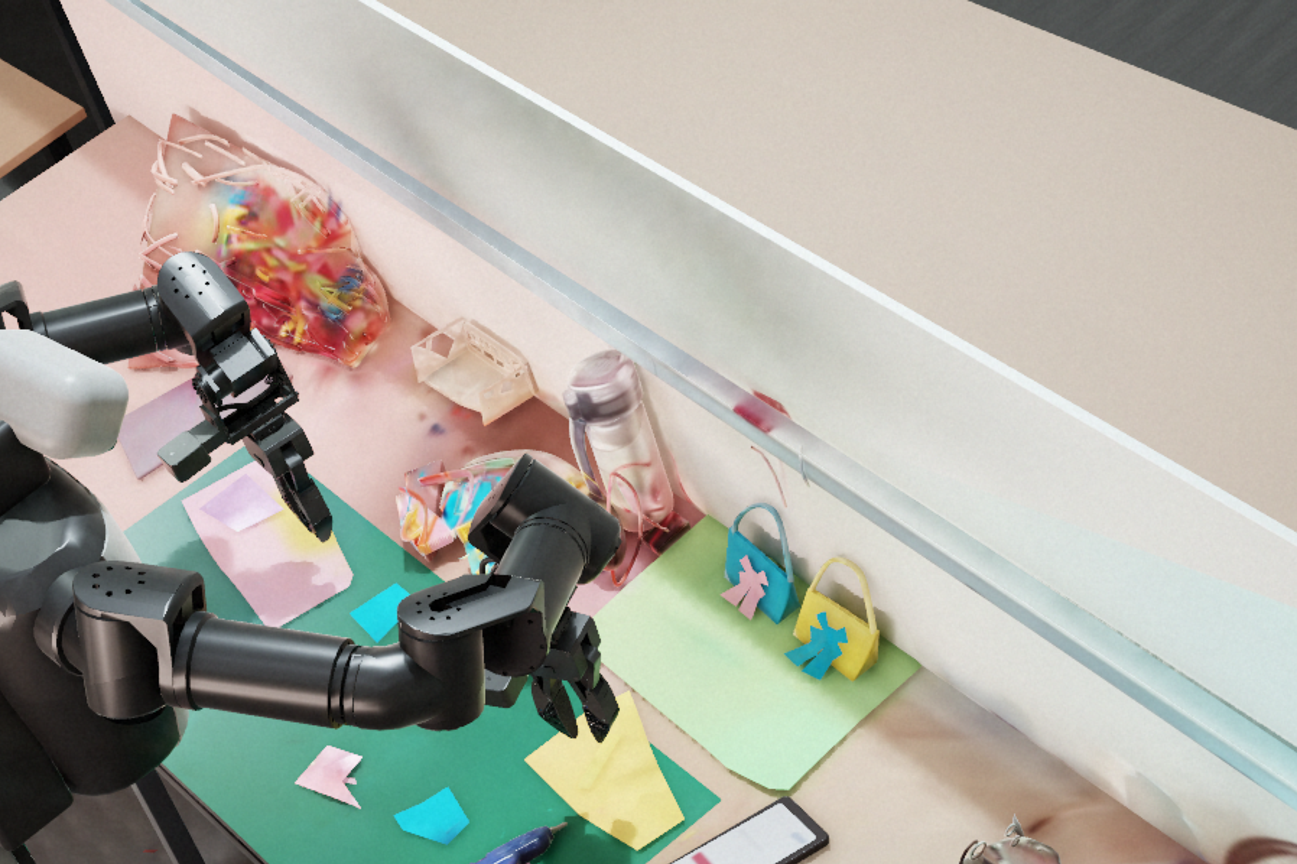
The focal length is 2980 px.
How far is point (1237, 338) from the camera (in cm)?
345.0
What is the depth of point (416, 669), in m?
2.71
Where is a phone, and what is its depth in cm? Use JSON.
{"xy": [789, 840], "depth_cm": 312.5}
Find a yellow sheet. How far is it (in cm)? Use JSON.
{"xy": [623, 782], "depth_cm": 325.8}
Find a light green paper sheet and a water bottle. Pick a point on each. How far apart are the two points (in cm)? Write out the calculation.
Light green paper sheet: at (675, 606), depth: about 341.6 cm
Water bottle: at (626, 452), depth: about 342.9 cm
Offset in the image plane: about 18.5 cm
Depth offset = 342.9 - 341.6 = 1.3 cm
Total distance = sqrt(offset in the image plane^2 + depth offset^2) = sqrt(18.5^2 + 1.3^2) = 18.5 cm
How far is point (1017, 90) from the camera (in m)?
3.88
